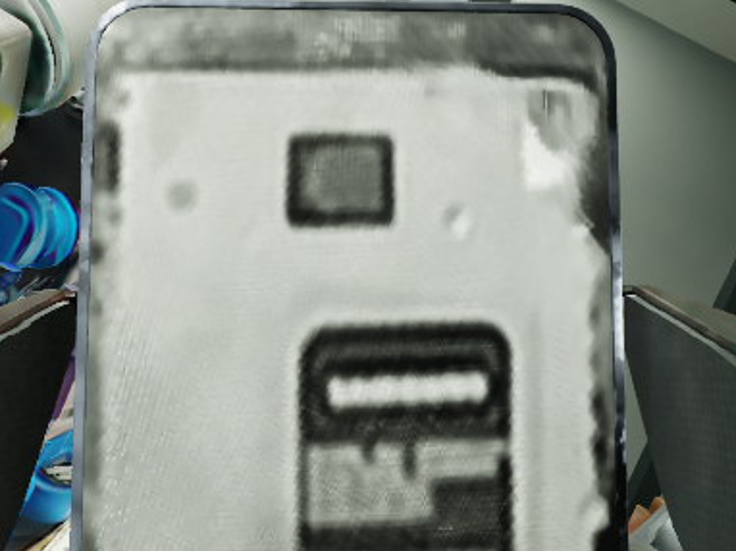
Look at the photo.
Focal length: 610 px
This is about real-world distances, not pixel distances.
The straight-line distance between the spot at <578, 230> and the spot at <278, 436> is 5.0 cm.
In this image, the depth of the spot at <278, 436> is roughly 8.5 cm.
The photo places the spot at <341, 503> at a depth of 8.5 cm.
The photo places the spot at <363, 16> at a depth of 8.3 cm.
